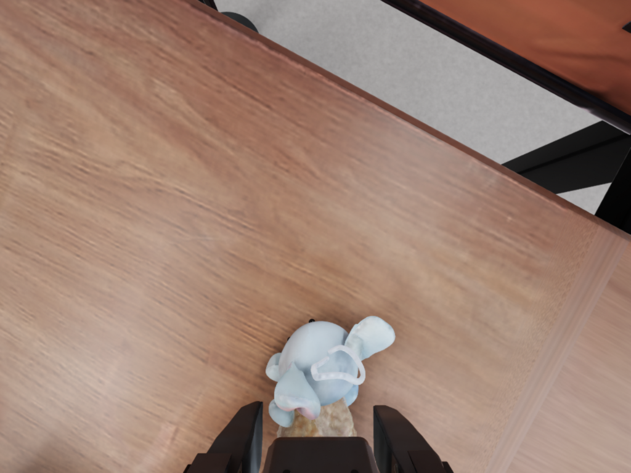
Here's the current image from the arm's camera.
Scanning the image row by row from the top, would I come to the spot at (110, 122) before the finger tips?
yes
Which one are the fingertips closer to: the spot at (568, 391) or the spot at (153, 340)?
spot at (153, 340)
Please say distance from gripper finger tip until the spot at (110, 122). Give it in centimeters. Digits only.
20.0
